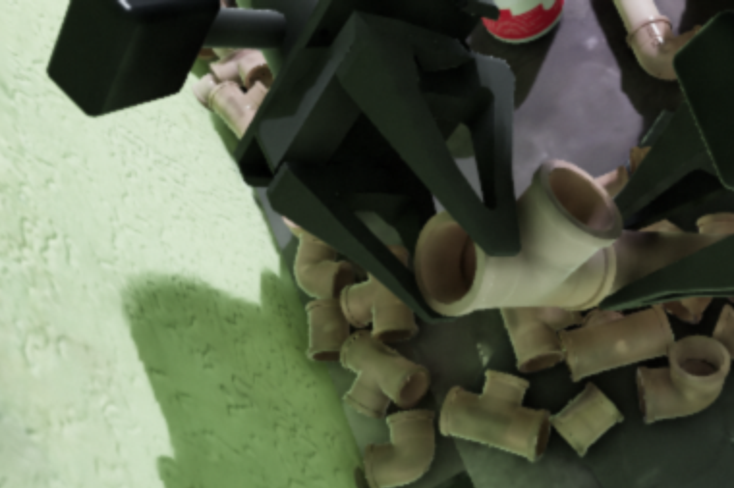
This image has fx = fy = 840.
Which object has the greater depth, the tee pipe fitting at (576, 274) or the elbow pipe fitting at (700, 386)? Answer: elbow pipe fitting
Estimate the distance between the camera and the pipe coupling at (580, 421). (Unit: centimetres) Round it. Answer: 55
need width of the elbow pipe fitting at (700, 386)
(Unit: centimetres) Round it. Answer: 5
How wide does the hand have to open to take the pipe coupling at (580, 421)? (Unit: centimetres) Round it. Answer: 4
